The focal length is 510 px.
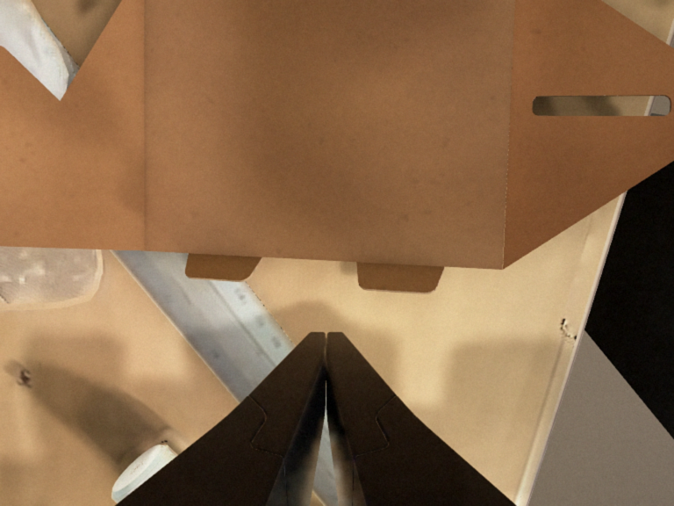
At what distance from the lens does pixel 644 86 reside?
0.118 m

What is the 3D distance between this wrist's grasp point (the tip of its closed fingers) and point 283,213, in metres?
0.037

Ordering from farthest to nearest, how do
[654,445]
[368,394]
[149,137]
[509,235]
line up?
[654,445] → [149,137] → [509,235] → [368,394]

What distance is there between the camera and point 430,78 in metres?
0.130

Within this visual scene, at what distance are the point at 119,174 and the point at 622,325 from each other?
11.39 inches

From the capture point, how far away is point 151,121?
5.77 inches

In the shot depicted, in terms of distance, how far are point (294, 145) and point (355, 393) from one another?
7.3 centimetres

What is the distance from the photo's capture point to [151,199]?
0.148 metres

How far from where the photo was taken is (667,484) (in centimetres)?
109.0

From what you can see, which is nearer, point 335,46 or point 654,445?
point 335,46

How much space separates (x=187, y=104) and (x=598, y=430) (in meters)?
1.158

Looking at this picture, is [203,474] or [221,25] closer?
[203,474]

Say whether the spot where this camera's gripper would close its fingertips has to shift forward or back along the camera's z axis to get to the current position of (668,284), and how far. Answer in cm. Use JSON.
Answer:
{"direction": "forward", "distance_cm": 13.9}

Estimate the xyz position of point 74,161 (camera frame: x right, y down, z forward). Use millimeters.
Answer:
(-75, -26, 144)

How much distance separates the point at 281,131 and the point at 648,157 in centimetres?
9.0

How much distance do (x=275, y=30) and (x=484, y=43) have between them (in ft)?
0.182

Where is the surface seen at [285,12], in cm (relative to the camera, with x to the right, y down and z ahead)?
(-1.4, -6.5, 13.7)

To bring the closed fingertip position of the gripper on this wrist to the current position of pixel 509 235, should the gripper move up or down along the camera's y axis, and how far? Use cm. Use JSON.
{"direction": "up", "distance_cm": 2.7}

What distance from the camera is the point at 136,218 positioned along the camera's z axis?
0.149 m

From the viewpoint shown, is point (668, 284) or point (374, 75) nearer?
point (374, 75)

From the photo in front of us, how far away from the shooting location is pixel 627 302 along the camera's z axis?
11.87 inches

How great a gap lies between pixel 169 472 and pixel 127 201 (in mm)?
99

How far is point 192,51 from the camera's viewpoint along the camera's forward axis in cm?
14.3

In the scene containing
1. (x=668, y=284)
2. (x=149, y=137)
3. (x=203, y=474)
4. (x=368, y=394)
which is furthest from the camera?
(x=668, y=284)

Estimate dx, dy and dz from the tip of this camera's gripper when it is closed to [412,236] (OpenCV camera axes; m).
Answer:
(0.022, -0.027, 0.004)

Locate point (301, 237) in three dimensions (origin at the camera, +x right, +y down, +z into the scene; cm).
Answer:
(-1.0, -0.4, 13.8)

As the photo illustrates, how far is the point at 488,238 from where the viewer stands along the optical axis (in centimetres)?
12.6
